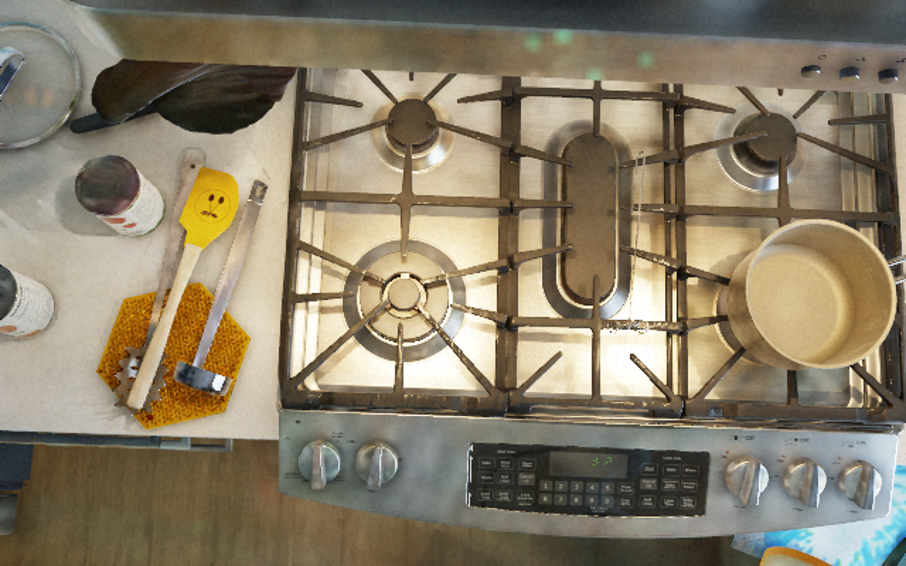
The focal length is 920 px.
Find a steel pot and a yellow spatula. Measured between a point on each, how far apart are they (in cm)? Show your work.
Steel pot: pixel (790, 313), depth ~ 114.6 cm
Yellow spatula: pixel (218, 188), depth ~ 120.1 cm
Difference in the image plane ~ 74.1 cm
Depth difference = 120.1 - 114.6 = 5.5 cm
Total distance = sqrt(difference in the image plane**2 + depth difference**2) = sqrt(74.1**2 + 5.5**2) = 74.3 cm
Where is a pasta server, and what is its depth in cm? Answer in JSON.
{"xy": [125, 382], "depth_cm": 113.4}
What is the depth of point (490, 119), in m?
1.265
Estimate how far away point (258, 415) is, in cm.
115.4
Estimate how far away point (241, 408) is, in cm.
115.5
